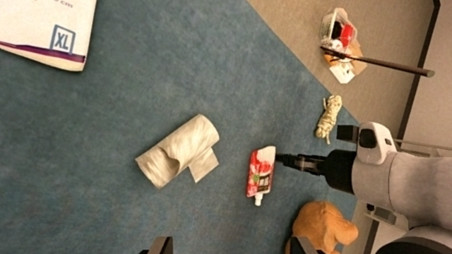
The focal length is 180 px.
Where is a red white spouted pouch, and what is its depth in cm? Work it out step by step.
Position in the image: (262, 165)
Edge pixels: (257, 198), (264, 148)
Span in the image = sqrt((264 - 257)^2 + (198 - 148)^2) = 50 px
Physical span ≈ 13.8 cm
Distance from the camera = focal length * physical span / span in the image = 180 * 13.8 / 50 = 49.7 cm
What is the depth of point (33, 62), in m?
0.260
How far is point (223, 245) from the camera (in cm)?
46.9
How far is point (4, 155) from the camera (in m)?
0.254
